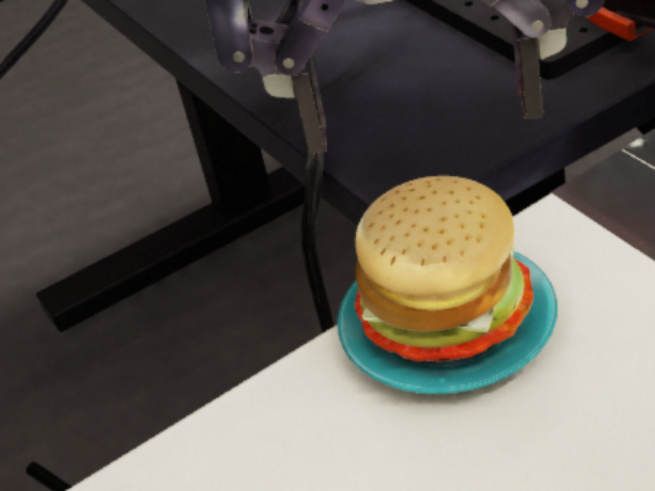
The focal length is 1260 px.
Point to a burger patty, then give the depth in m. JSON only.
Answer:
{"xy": [387, 313], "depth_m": 0.530}

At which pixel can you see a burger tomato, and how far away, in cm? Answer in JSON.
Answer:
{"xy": [518, 315], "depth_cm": 54.1}

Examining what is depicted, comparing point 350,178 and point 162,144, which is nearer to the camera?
point 350,178

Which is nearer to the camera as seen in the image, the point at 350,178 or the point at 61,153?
the point at 350,178

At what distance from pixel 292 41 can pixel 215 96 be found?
0.317 meters

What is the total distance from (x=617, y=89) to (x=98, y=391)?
3.749 feet

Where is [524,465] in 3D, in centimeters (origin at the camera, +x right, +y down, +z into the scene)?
(7.9, 8.8, 50.2)

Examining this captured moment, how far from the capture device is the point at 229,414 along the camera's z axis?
1.813 feet

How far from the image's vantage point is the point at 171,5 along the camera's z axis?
0.860 metres

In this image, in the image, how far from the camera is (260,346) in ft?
5.608

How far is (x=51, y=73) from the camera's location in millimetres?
2381

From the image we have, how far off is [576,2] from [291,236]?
1429mm

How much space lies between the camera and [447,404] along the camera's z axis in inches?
21.04

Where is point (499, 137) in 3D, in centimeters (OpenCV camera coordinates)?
(9.3, -5.8, 67.8)

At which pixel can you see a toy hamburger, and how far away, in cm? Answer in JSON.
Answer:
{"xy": [461, 213], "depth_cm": 52.5}

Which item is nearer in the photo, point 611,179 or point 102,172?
point 611,179

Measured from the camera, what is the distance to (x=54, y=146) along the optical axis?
2.184 metres

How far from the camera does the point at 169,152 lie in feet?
6.919

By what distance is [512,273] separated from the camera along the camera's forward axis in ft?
1.809

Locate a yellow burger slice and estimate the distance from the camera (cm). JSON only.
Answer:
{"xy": [433, 303], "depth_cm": 51.7}

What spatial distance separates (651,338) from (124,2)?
483mm
